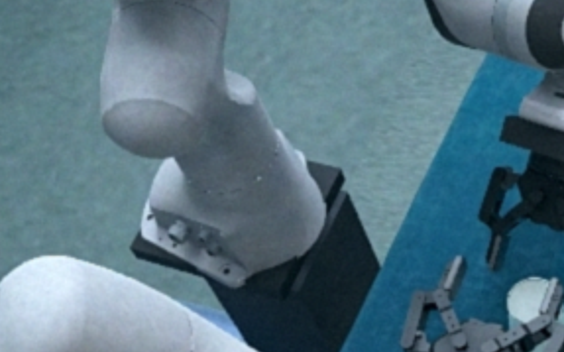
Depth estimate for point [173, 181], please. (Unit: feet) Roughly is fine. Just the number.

5

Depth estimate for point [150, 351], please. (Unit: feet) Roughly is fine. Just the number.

3

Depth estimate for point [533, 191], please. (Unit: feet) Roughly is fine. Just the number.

5

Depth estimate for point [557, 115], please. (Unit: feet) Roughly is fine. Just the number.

4

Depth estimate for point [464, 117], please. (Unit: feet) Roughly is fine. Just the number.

6

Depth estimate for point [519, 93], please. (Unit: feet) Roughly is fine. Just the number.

5

